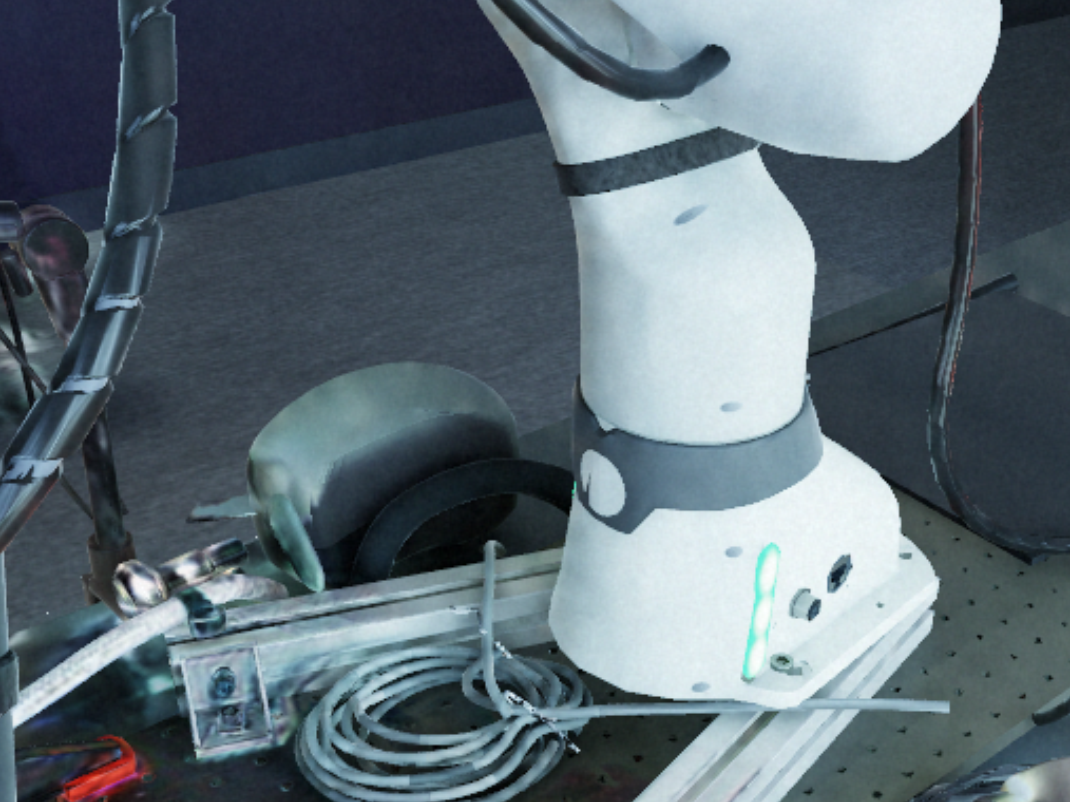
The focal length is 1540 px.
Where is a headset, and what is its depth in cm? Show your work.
Pixel: (385, 482)
Edge pixels: (337, 377), (401, 560)
Size in the image = √((401 − 337)² + (560 − 377)²) = 194 px
Real size ≈ 12.1 cm
Depth = focal length × real size ÷ size in the image = 1540 × 12.1 ÷ 194 = 96.1 cm
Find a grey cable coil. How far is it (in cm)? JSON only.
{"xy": [402, 678], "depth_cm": 85.5}
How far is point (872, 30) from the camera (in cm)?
56.1
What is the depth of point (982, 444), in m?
1.104
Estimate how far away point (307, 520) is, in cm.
88.7
